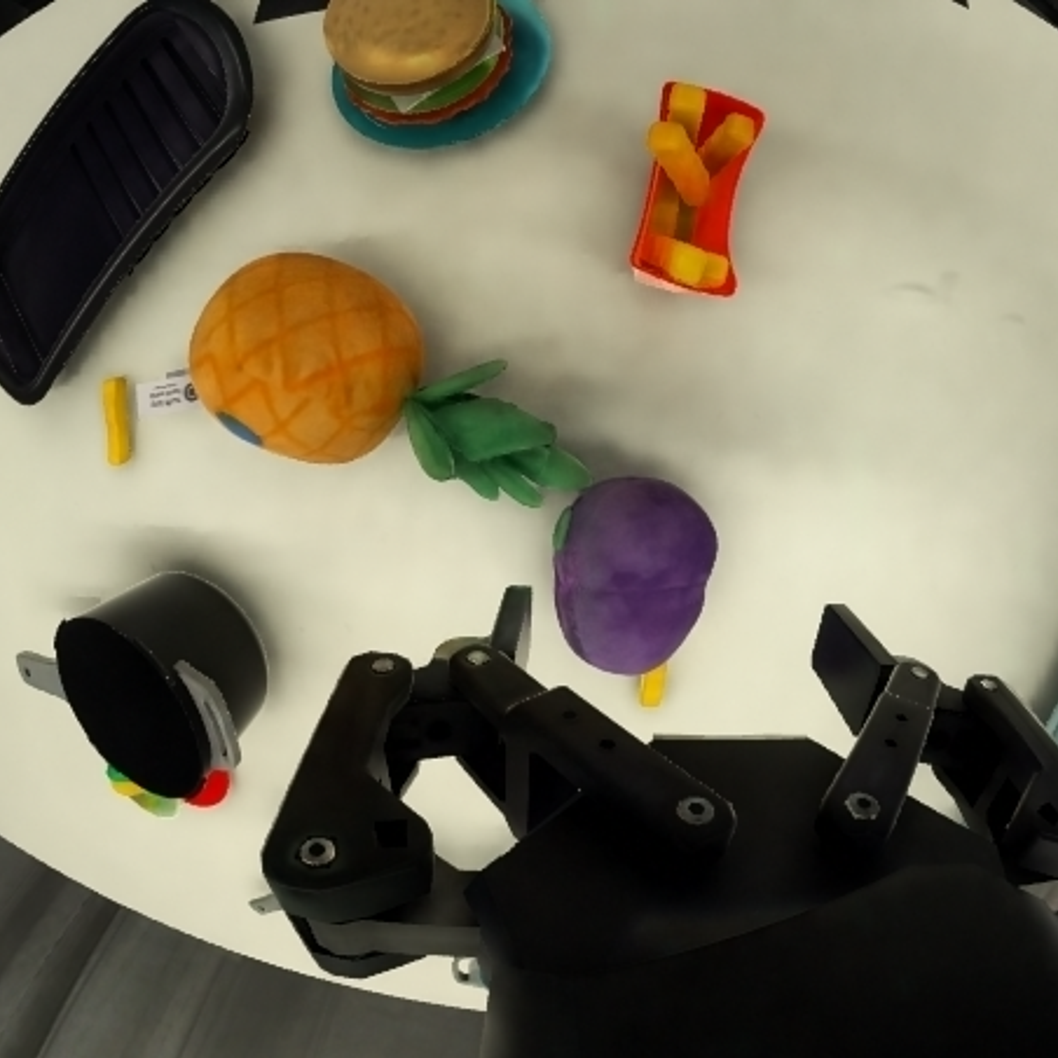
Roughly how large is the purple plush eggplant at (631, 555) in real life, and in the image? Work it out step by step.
True size ≈ 8.2 cm
Edges: (601, 671), (652, 478)
Size in the image = √((652 - 601)² + (671 - 478)²) = 200 px
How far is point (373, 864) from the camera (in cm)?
6.2
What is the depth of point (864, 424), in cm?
24.4
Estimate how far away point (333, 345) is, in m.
0.171
